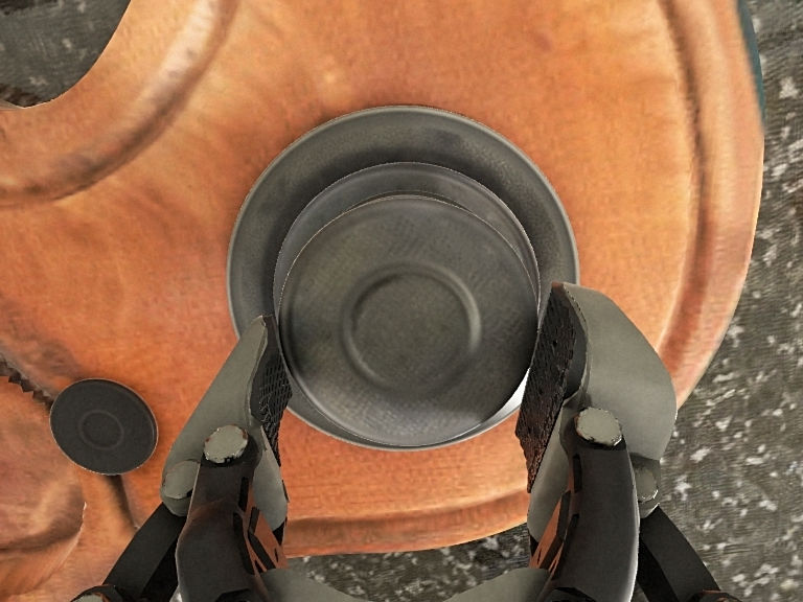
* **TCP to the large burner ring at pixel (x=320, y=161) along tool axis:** 53mm
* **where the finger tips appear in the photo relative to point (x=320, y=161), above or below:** below
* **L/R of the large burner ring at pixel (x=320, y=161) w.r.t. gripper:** left
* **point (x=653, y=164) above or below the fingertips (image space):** above
